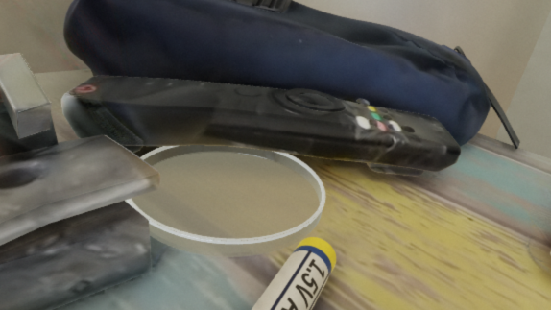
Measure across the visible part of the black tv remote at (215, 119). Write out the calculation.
Actual size ~ 17.4 cm
Opposite edges: (61, 107), (454, 140)
Apparent size = sqrt((454 - 61)**2 + (140 - 107)**2) = 394 px
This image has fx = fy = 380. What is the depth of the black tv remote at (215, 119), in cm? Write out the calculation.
Distance from the camera = focal length * actual size / apparent size = 380 * 17.4 / 394 = 16.8 cm
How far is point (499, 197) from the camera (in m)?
0.209
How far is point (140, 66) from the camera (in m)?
0.204
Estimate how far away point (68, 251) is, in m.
0.096
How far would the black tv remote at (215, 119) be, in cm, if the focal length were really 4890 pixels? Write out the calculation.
Distance from the camera = focal length * actual size / apparent size = 4890 * 17.4 / 394 = 216.0 cm
